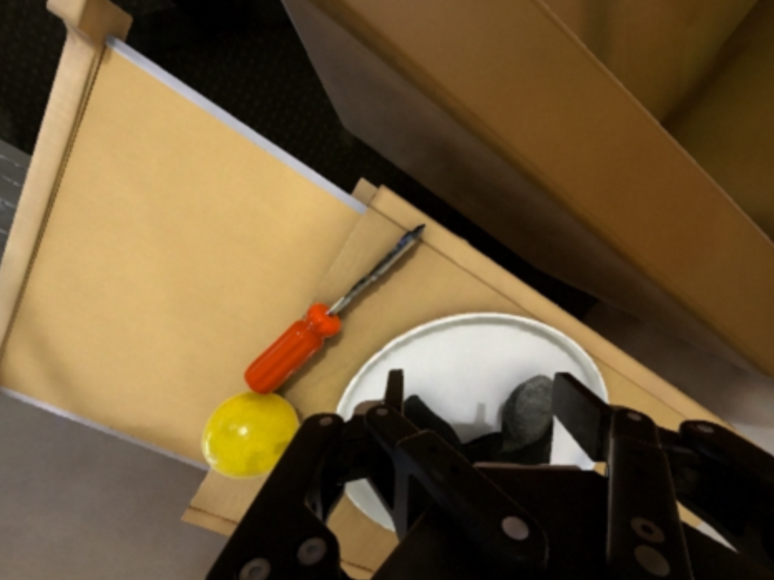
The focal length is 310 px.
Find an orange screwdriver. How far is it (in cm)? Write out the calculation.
Location: (269, 369)
Opposite edges: (250, 388), (424, 224)
Size in the image = √((424 − 250)² + (388 − 224)²) = 239 px
Actual size ≈ 18.8 cm
Depth = focal length × actual size / size in the image = 310 × 18.8 / 239 = 24.4 cm
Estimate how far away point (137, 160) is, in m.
0.25
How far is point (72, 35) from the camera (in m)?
0.22
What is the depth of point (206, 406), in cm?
32.5
